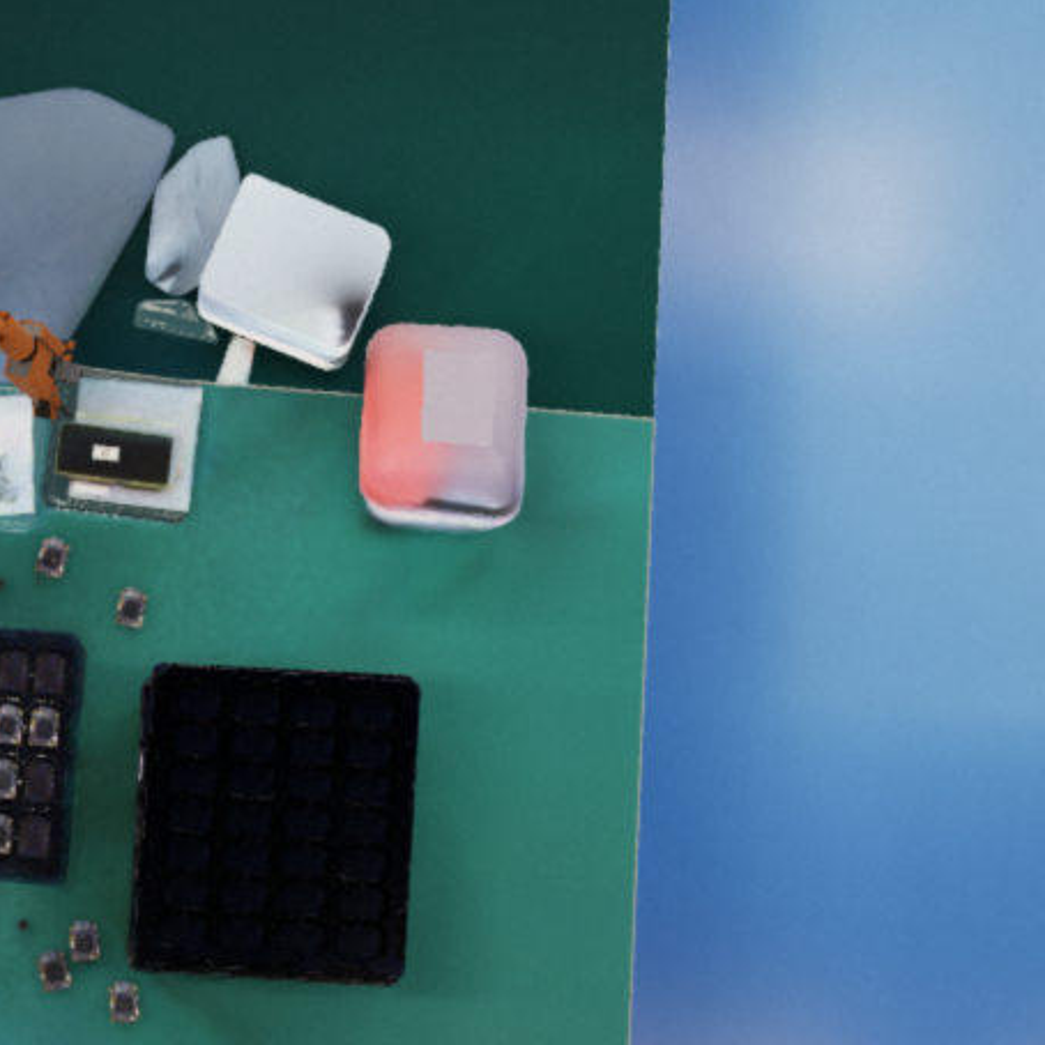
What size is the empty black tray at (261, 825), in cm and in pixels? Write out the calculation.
Actual span ≈ 40.2 cm
Edge pixels: (267, 973), (285, 672)
Span in pixels = √((285 − 267)² + (973 − 672)²) = 302 px
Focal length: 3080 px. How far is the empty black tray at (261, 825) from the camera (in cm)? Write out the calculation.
Depth = focal length × actual span ÷ span in pixels = 3080 × 40.2 ÷ 302 = 410.0 cm
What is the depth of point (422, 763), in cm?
445.2
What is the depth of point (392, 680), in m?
4.189
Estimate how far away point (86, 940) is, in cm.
430.1
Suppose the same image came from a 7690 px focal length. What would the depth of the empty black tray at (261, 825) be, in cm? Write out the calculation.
Depth = focal length × actual span ÷ span in pixels = 7690 × 40.2 ÷ 302 = 1023.6 cm
